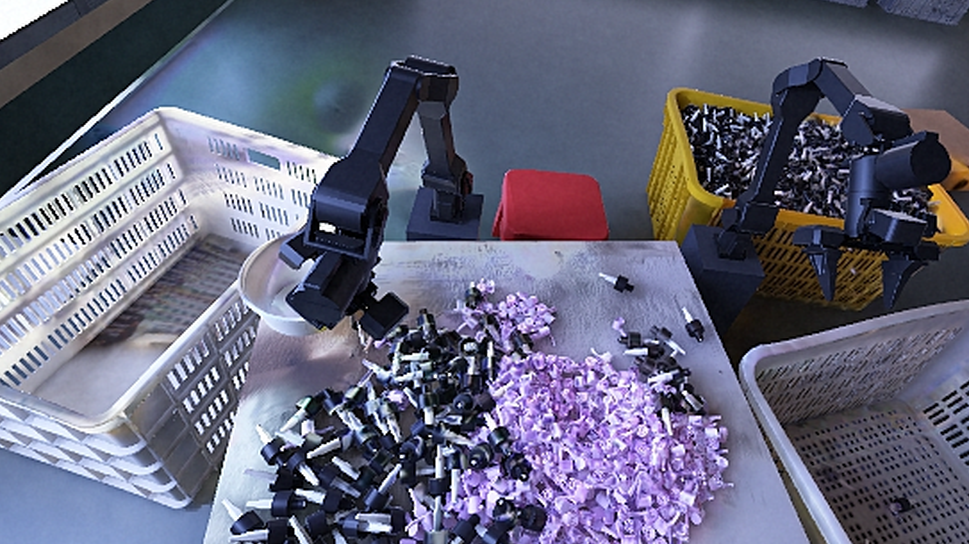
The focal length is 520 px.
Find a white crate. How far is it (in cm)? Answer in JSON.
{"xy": [125, 377], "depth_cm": 113.5}
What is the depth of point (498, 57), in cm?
245.7
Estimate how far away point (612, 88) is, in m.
2.451
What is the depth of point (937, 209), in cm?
153.3
